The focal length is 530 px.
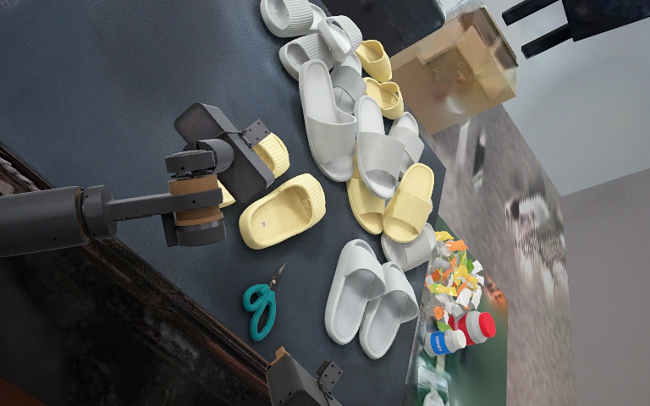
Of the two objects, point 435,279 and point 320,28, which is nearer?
point 320,28

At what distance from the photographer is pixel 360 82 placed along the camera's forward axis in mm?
1342

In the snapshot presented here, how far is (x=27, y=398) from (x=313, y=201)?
24.27 inches

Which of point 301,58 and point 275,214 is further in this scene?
point 301,58

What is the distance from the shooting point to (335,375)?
0.75 meters

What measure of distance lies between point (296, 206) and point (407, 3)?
1.06 metres

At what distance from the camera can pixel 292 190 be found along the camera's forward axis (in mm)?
1086

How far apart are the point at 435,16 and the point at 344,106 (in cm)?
70.0

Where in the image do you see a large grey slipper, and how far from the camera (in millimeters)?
(332, 156), 1192 millimeters

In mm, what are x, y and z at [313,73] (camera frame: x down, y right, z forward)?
(-294, -26, 1208)

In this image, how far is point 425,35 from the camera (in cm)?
187.7

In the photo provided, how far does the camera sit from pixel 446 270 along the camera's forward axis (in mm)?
1552

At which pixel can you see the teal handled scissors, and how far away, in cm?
(264,293), 93.9 cm

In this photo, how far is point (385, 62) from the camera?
59.81 inches

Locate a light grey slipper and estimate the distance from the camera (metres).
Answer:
[355, 260], 1.111 metres

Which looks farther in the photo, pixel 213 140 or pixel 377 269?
pixel 377 269

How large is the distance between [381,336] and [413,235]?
27.8cm

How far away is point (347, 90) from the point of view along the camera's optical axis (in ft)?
4.29

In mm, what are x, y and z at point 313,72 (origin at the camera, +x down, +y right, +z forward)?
(-296, -26, 1208)

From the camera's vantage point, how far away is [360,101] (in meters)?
1.30
